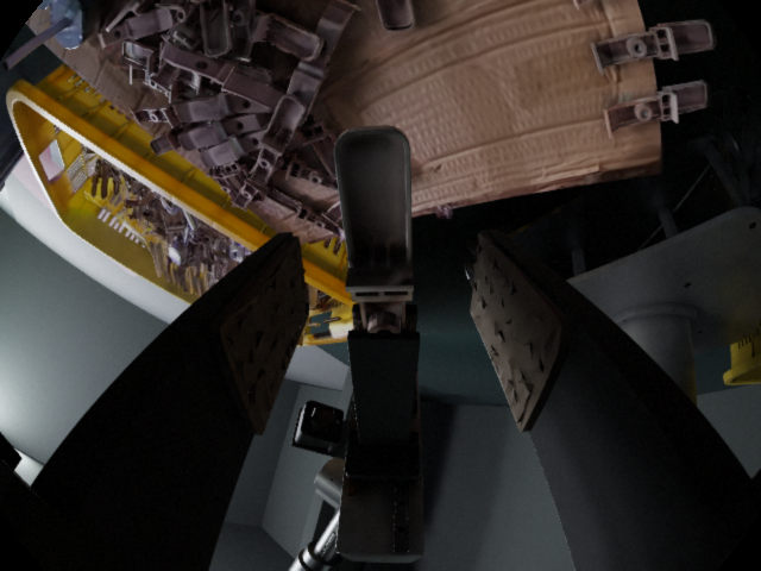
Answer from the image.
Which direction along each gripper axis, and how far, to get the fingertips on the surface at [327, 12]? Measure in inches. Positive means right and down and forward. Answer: (-1.4, -4.9, 4.2)
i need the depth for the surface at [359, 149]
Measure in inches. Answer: 3.0
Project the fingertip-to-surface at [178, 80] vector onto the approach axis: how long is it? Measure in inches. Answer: 5.7
